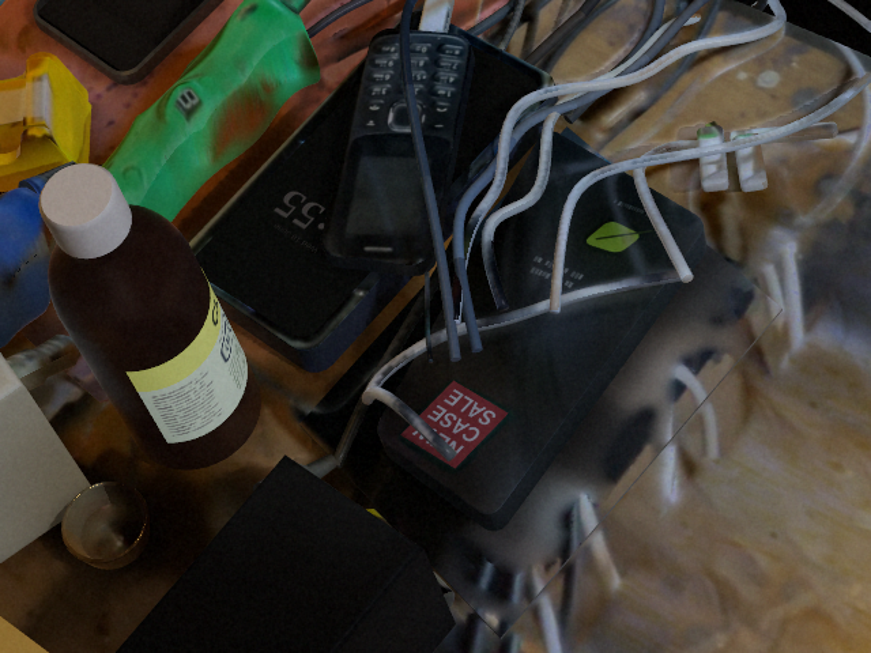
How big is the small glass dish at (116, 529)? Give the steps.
Physical size ≈ 3.6 cm
Edge pixels: (61, 525), (149, 525)
Size in the image = 149 − 61 = 88 px
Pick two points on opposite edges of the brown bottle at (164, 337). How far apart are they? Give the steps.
Physical size ≈ 5.5 cm
Edge pixels: (94, 376), (221, 307)
Size in the image = √((221 − 94)² + (376 − 307)²) = 145 px
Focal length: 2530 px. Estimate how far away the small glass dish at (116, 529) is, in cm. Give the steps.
Depth = focal length × physical size / size in the image = 2530 × 3.6 / 88 = 103.5 cm
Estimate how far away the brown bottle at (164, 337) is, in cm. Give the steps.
Depth = focal length × physical size / size in the image = 2530 × 5.5 / 145 = 96.0 cm
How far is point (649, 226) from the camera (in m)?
1.022
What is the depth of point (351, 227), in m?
1.031
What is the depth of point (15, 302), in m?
1.027
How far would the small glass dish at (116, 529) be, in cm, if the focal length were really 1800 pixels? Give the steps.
Depth = focal length × physical size / size in the image = 1800 × 3.6 / 88 = 73.6 cm
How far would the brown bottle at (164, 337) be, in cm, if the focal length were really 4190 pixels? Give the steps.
Depth = focal length × physical size / size in the image = 4190 × 5.5 / 145 = 158.9 cm
